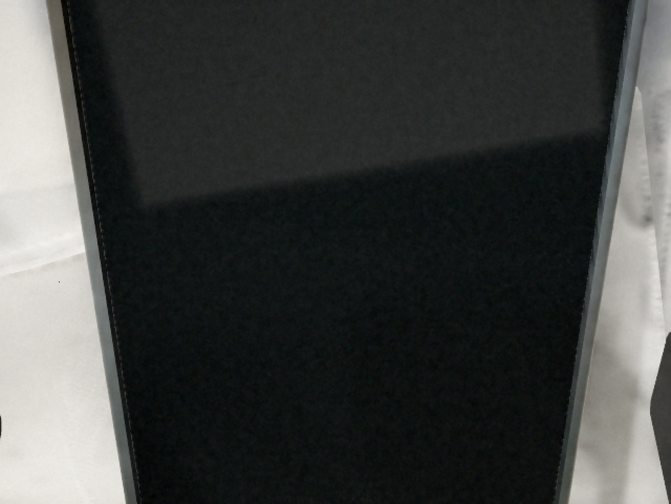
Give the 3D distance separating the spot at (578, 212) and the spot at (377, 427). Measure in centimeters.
4.9 centimeters

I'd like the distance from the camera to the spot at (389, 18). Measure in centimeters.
11.6 centimeters

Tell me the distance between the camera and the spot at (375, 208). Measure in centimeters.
12.9 centimeters

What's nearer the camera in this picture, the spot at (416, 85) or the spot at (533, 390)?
the spot at (416, 85)

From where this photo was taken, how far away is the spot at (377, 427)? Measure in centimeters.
14.9 centimeters

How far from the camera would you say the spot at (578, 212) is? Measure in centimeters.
13.0 centimeters

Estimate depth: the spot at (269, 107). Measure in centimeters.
12.2 centimeters

